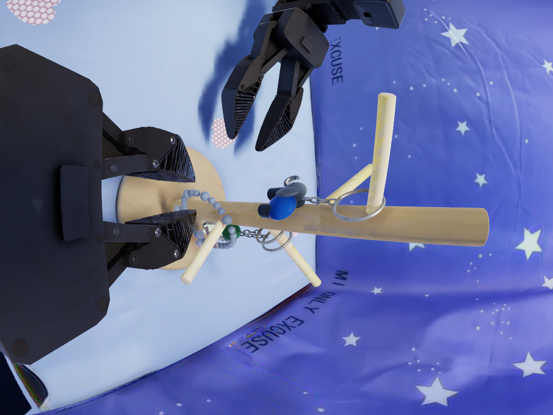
**what depth is the blue-grey beaded bracelet at (206,195) at
(A) 19 centimetres
(B) 10 centimetres**
(A)

**Is the elephant charm keychain at (297,192) nearer to the point the photo was taken from than the spot at (145,129)?
(A) Yes
(B) No**
(B)

**Would the spot at (552,192) be more than 9 centimetres from the camera in this shot?
(A) Yes
(B) No**
(A)

**Where along the depth axis is the spot at (506,283), counting from the camera?
(A) 76 centimetres
(B) 46 centimetres
(C) 28 centimetres**
(C)

**distance from camera to the spot at (536,140)?
(A) 22 centimetres
(B) 37 centimetres**
(A)

**How far back from the lens is the spot at (367,47)?
(A) 38 centimetres
(B) 20 centimetres
(C) 72 centimetres**
(A)

